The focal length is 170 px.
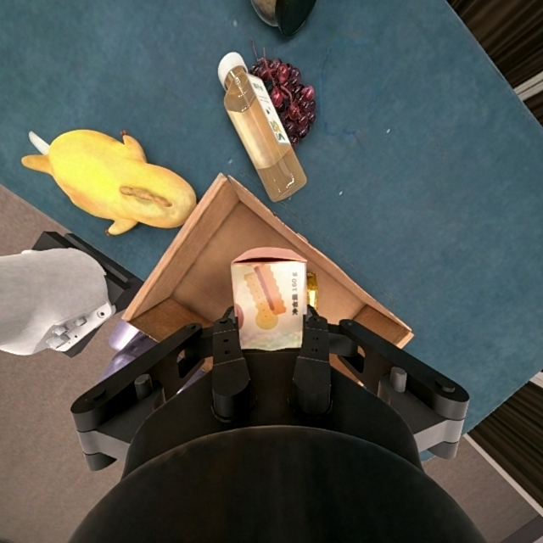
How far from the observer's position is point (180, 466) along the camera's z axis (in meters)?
0.023

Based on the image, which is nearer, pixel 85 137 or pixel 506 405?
pixel 85 137

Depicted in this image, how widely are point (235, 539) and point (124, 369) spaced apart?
82mm

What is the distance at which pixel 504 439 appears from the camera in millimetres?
815

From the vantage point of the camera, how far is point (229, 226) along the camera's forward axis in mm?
332

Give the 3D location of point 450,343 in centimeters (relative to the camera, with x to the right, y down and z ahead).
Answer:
(42.1, 16.8, 40.0)

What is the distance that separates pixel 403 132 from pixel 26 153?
2.219 ft

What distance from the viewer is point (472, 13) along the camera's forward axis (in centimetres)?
45.4

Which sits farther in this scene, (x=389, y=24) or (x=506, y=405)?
(x=506, y=405)

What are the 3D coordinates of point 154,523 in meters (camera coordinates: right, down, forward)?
(-0.013, 0.027, 0.018)

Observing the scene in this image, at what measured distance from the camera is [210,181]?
319 millimetres

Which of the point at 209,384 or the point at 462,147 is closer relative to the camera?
the point at 209,384

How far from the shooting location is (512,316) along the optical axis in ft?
1.278

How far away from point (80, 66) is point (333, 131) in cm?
43.5

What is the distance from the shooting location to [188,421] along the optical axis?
5.2 cm

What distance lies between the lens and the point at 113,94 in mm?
289

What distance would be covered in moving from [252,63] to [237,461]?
457mm

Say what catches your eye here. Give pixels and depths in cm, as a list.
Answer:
- yellow animal toy (155, 196): 23.1 cm
- clear bottle (286, 180): 25.9 cm
